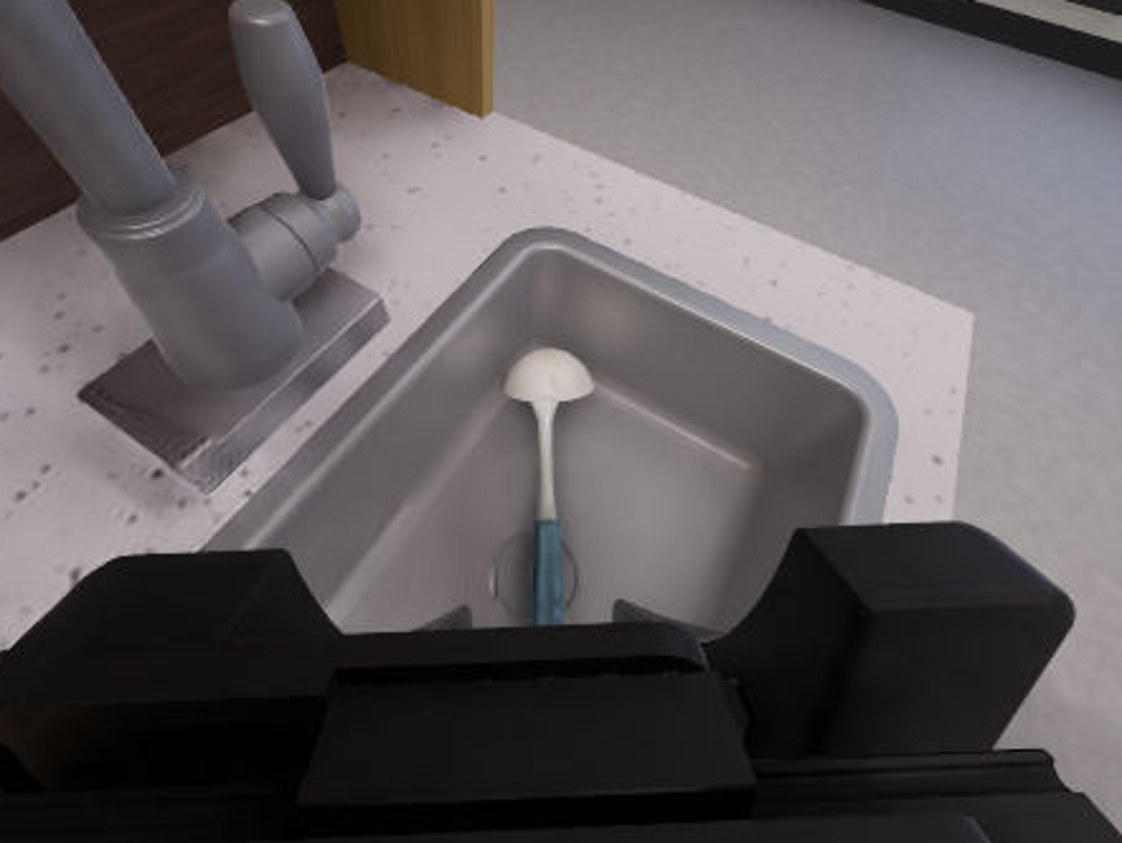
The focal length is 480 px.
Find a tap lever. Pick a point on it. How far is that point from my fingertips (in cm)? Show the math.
Where the fingertips would meet: pixel (542, 619), depth: about 15.2 cm
Tap lever: pixel (270, 87), depth: about 13.3 cm
Ahead = object depth - fingertip depth = 13.3 - 15.2 = -1.9 cm
Right of the fingertips: about -7.5 cm
Down from the fingertips: about -15.3 cm
Total distance = sqrt(ahead^2 + right^2 + down^2) = sqrt((-1.9)^2 + (-7.5)^2 + (-15.3)^2) = 17.1 cm
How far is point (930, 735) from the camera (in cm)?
5.0
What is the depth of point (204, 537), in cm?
15.1
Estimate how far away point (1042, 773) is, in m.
0.04
